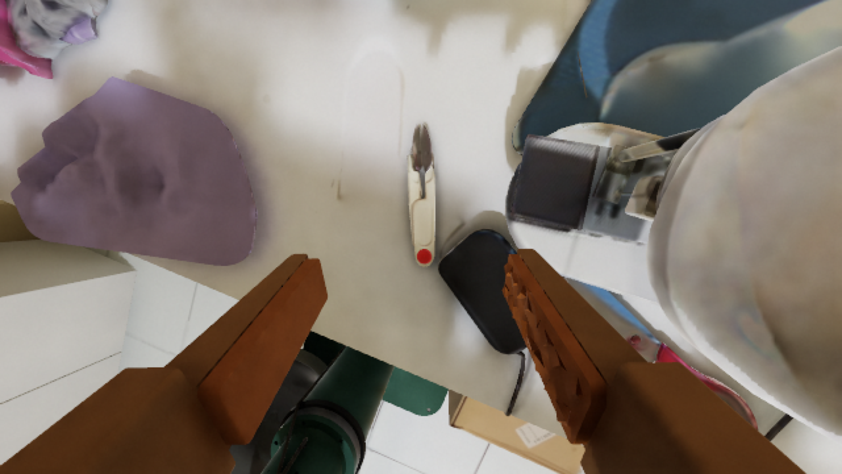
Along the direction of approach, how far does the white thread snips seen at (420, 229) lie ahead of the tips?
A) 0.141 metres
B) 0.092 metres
A)
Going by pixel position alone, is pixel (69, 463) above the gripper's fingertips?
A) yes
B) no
B)
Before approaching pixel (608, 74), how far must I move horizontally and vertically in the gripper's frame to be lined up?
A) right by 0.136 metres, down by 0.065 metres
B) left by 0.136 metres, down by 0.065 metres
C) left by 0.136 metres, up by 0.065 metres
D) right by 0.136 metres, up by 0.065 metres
D)
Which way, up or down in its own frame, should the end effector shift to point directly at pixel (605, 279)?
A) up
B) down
B)
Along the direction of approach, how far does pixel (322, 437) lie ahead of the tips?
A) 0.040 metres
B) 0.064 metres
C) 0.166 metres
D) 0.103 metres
C)
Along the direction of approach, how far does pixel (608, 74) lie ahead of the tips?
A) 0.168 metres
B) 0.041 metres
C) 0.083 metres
A)
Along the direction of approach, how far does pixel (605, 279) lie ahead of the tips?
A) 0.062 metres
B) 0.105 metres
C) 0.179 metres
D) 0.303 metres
A)
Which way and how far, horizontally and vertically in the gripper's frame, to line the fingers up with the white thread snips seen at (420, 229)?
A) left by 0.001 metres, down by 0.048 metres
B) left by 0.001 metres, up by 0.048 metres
A)
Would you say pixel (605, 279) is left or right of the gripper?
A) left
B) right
B)
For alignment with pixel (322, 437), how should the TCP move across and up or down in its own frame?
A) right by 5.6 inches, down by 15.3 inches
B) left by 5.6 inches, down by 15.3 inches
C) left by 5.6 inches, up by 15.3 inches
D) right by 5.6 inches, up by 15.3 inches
B)
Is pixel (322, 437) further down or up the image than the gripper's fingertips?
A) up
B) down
B)
